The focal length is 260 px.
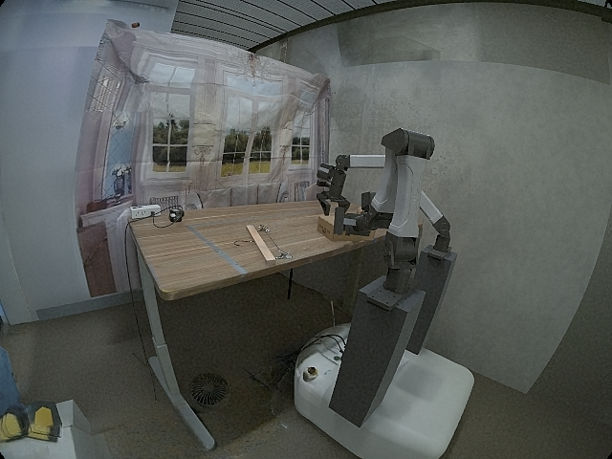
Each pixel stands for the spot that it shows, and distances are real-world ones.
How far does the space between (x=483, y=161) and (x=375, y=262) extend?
3.370 ft

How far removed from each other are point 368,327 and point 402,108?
4.794ft

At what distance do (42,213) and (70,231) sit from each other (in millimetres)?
248

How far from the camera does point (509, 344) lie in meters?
1.161

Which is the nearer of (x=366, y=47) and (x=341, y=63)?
(x=366, y=47)

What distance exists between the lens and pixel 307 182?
1811 millimetres

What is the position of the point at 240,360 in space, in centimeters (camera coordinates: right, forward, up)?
(-38.9, 138.3, -77.5)

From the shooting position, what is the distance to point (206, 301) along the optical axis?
1.918 metres

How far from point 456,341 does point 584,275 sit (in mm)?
941

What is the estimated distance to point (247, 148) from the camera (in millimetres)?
1339

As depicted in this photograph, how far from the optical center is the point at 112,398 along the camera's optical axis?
867 mm

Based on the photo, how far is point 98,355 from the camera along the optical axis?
3.587 ft

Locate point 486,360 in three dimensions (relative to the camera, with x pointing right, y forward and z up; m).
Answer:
(1.180, 1.270, -0.861)

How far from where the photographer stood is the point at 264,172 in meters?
1.501

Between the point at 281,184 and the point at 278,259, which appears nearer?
the point at 278,259

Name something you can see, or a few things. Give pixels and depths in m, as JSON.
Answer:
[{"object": "wooden hanger", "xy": [253, 234], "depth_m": 0.927}, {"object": "white electronic box", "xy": [137, 210], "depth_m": 0.975}]

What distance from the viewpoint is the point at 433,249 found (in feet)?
3.290

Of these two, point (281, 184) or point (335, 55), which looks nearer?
point (281, 184)
